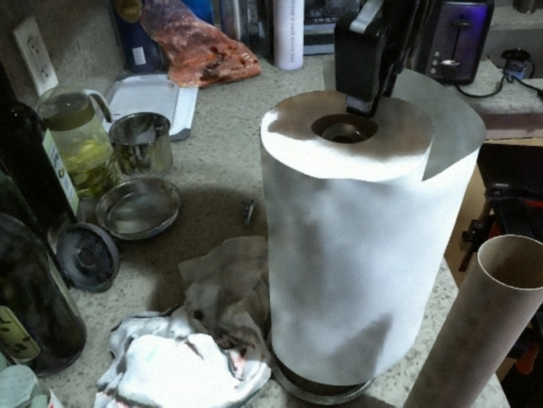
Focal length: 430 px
<question>What's the camera depth reading for the empty cardboard tube @ 483,327 (m)?</question>
<answer>Around 0.275 metres.</answer>
<question>what is the distance from camera to point 259,218 minus the distance to the dark green bottle @ 9,273
[m]</question>
<answer>Around 0.296 metres.</answer>
<question>Given 1 metre, is the steel cup @ 156,157 nearer the camera than that? Return a boolean.</question>
<answer>True</answer>
<question>the depth at the white paper towel roll @ 380,240 (m)?</question>
<answer>Around 0.300 metres.</answer>
<question>Can you see whether point 526,19 or the dark round lid @ 98,249 is farther from the camera?</question>
<answer>Point 526,19.</answer>
<question>How far from the camera would you say point 470,318 is (m)?</question>
<answer>Around 0.279 metres.</answer>
